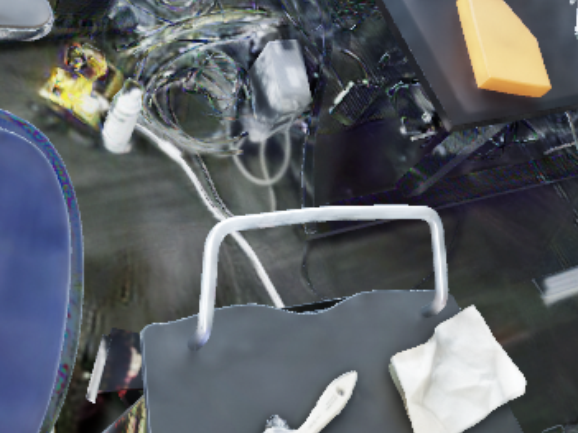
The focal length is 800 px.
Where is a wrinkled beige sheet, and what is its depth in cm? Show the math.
Position in the image: (456, 381)
Opposite edges: (428, 341), (478, 421)
Apparent size = √((478 − 428)² + (421 − 341)²) = 94 px
Real size ≈ 9.8 cm
Depth = focal length × real size / apparent size = 800 × 9.8 / 94 = 83.4 cm
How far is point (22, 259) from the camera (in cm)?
97.4
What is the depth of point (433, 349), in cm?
86.7
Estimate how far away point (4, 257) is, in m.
0.97
